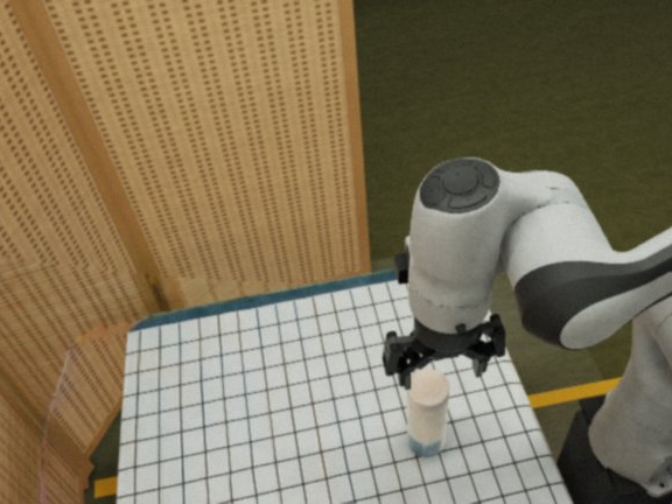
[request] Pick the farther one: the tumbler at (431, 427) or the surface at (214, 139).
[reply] surface at (214, 139)
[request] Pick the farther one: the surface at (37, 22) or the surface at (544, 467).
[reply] surface at (37, 22)
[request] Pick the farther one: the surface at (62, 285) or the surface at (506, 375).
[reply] surface at (62, 285)
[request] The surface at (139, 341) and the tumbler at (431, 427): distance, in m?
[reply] 0.61
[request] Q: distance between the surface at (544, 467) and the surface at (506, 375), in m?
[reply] 0.18
